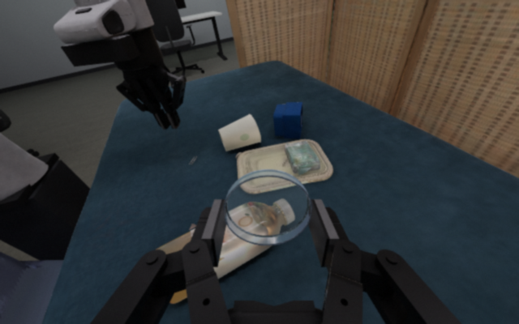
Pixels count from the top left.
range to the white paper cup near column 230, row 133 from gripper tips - 321mm
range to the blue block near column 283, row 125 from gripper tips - 341mm
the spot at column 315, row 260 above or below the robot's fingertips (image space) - below
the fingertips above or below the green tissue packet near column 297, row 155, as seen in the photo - below
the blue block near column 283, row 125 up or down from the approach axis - down
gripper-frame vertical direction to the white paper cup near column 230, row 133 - down
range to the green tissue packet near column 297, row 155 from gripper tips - 264mm
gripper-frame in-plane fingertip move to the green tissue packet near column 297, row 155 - 67mm to the right, 69mm down
